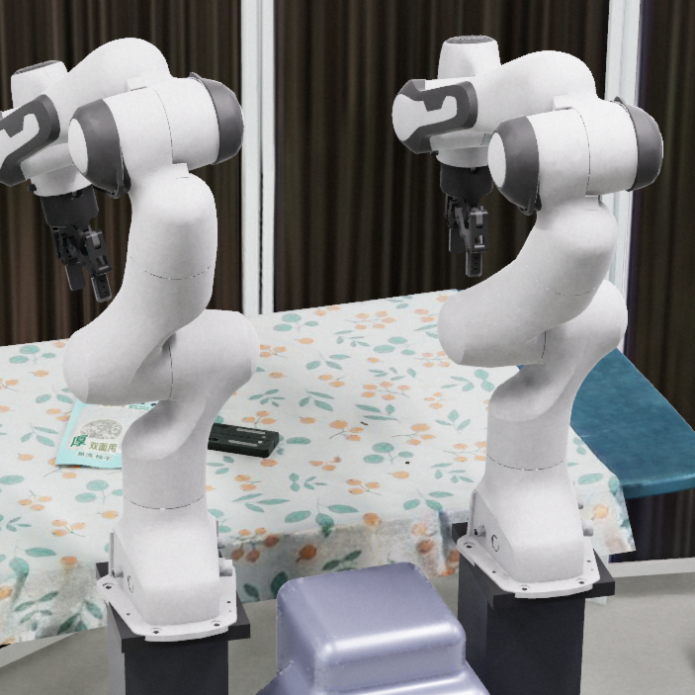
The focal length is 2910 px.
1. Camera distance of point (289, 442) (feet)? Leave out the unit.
14.1
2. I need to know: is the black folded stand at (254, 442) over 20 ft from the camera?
Nope
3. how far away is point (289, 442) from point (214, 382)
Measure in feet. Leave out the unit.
1.9
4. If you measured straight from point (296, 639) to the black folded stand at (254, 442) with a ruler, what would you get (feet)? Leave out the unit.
1.7
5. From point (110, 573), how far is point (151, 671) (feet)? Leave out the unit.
0.5
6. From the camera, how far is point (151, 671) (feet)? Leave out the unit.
12.7
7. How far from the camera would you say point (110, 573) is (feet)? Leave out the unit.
12.7
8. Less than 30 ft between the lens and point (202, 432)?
Yep
